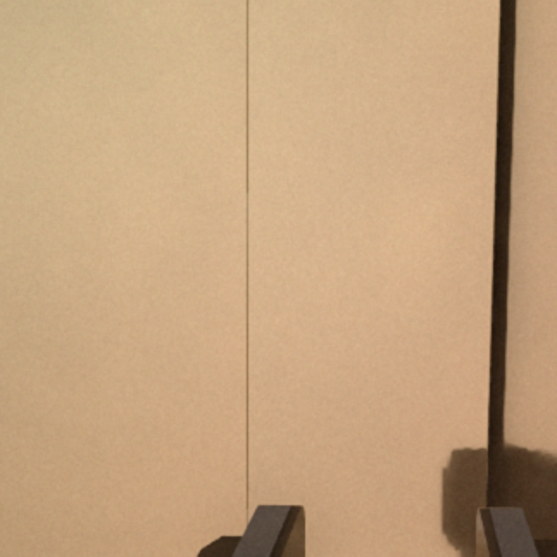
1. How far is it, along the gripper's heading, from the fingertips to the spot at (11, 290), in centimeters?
6.6
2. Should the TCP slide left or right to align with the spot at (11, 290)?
left
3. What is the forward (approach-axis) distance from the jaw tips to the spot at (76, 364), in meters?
0.065
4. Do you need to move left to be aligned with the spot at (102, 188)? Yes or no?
Yes.
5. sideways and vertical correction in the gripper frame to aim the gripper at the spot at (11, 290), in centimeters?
left by 8.3 / up by 3.5
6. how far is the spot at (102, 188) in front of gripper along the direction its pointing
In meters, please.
0.064
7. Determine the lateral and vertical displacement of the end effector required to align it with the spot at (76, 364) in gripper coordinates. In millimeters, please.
left by 69 / up by 19
